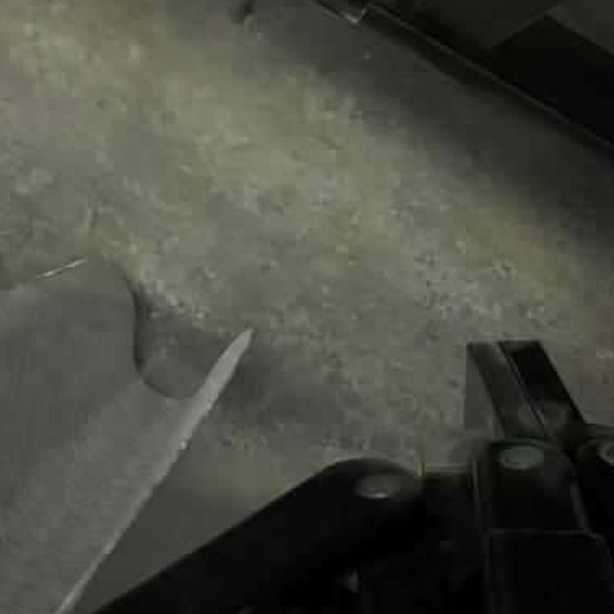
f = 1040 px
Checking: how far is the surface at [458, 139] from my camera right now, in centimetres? 105.9 centimetres
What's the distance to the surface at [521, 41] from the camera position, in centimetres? 94.9 centimetres
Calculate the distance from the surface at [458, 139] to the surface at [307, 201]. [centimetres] 16.7 centimetres
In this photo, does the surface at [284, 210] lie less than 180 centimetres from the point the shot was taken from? yes
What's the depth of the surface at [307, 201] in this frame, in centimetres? 106.5 centimetres
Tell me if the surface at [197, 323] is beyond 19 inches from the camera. yes
